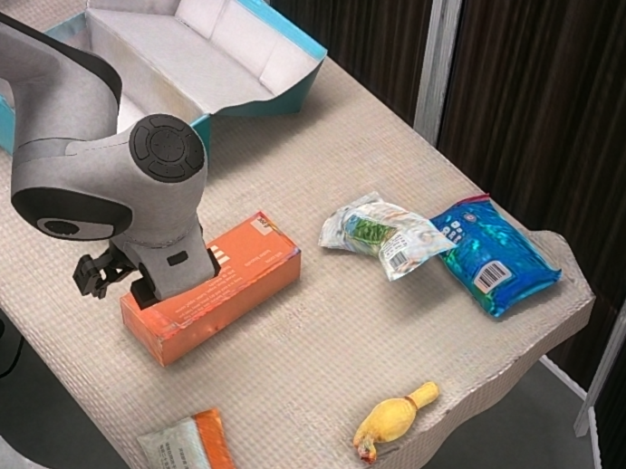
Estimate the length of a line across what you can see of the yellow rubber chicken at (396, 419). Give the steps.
Physical span: about 4.3 cm
Edge pixels: (380, 403), (406, 429)
Apparent span = sqrt((406 - 380)^2 + (429 - 403)^2) = 37 px
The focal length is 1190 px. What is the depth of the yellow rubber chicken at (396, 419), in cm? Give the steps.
Distance = focal length * physical span / apparent span = 1190 * 4.3 / 37 = 138.3 cm
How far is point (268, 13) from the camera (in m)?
1.74
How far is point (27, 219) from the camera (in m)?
1.10
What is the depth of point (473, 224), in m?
1.56
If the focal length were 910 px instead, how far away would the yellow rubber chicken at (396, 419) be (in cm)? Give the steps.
Distance = focal length * physical span / apparent span = 910 * 4.3 / 37 = 105.8 cm
